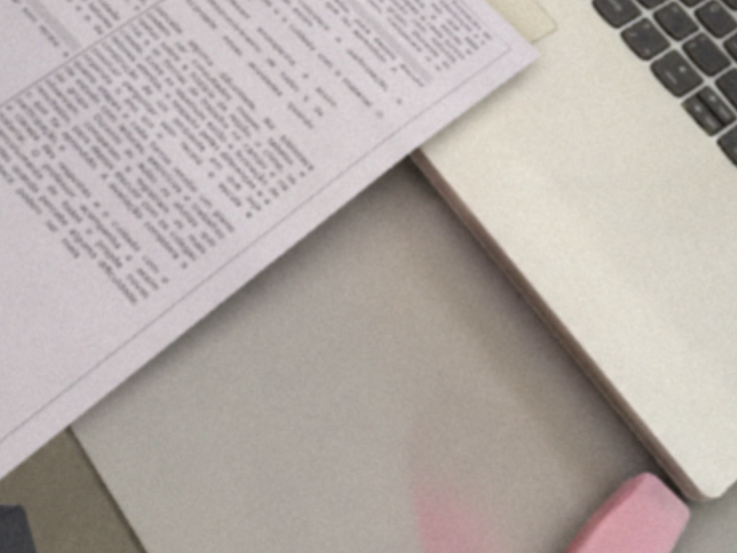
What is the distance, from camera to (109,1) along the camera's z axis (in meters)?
0.348

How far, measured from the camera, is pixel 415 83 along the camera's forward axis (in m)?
0.356

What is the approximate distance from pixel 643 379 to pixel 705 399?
0.98 inches

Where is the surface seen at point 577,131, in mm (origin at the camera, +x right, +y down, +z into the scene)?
(85, -59, 373)

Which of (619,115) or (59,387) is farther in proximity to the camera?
(619,115)

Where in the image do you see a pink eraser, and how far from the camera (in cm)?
(609, 537), 30.4 cm

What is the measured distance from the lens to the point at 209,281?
0.314 meters

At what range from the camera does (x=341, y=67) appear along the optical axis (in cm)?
35.2

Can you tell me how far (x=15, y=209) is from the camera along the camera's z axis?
315mm

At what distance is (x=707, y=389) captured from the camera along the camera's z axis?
33.7 centimetres

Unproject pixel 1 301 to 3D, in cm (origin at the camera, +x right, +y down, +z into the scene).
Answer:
(-12.2, 0.8, 30.3)

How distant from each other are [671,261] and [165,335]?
0.641 feet

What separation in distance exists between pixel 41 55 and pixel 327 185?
115 millimetres

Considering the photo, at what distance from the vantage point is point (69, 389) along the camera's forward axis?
0.295 meters

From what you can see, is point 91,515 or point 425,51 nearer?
point 425,51

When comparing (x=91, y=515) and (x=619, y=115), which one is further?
(x=91, y=515)

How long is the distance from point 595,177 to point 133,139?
179mm

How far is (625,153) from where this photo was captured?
0.374 m
